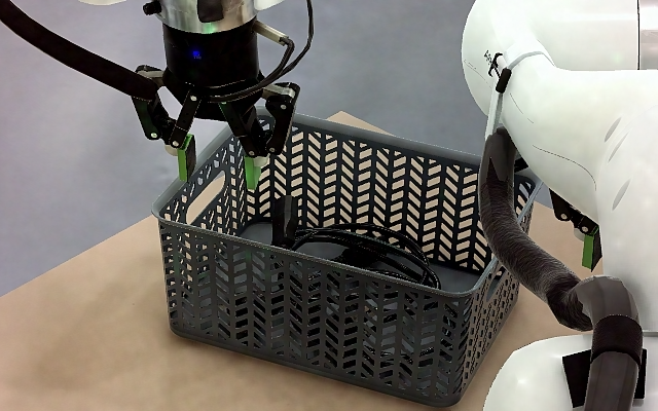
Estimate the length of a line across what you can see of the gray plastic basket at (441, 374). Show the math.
Actual size ≈ 34.3 cm
Edges: (156, 198), (518, 298)
Size in pixels = sqrt((518 - 156)^2 + (298 - 198)^2) = 376 px
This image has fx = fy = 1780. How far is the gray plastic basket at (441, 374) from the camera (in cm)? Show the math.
Distance = focal length * actual size / size in pixels = 1780 * 34.3 / 376 = 162.4 cm
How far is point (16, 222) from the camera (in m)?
3.44
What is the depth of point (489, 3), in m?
1.15
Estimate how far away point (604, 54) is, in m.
1.13
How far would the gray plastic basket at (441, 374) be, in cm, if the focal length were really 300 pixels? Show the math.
Distance = focal length * actual size / size in pixels = 300 * 34.3 / 376 = 27.4 cm
